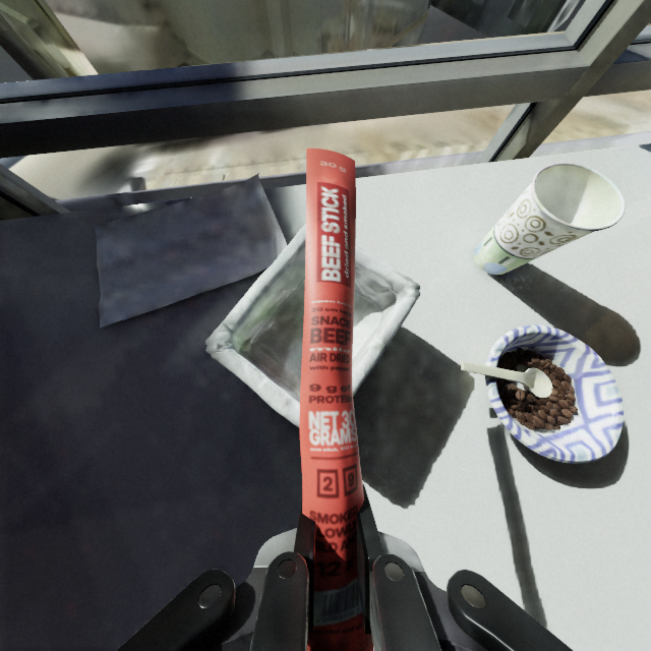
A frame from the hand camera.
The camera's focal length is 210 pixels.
- the patterned paper bowl at x=600, y=405 observed depth (inches): 9.7
- the coffee beans at x=544, y=417 observed depth (inches): 10.1
- range to the white spoon at x=538, y=377 (inches): 10.8
- distance from camera to the spot at x=292, y=251 (inches): 9.2
- the white patterned paper cup at x=538, y=211 compared to the dark rectangular sheet at x=248, y=225, nearer: white patterned paper cup
- depth of the red packet at x=333, y=487 (inches): 3.2
- the spot at x=549, y=81 camera depth (inches): 15.3
- camera-to-spot at x=451, y=535 distance (inches): 9.2
